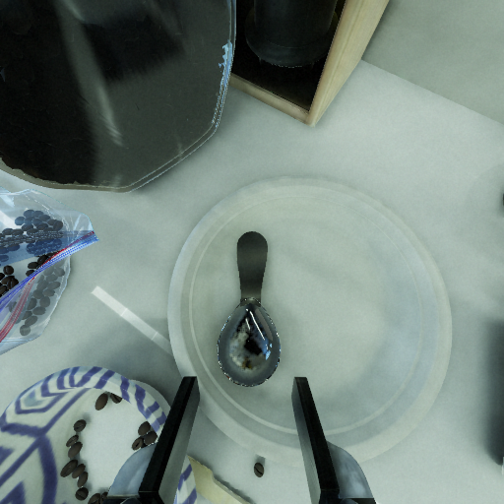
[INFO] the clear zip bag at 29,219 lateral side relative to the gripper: left
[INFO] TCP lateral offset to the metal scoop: left by 0.3 inches
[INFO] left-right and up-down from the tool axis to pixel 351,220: right by 3.9 inches and up by 3.4 inches
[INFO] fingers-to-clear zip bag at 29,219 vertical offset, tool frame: up by 3.6 inches
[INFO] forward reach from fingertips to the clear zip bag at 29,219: 2.0 inches
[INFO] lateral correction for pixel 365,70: right
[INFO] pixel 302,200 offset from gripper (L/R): right by 2.1 inches
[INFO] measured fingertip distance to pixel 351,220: 6.1 inches
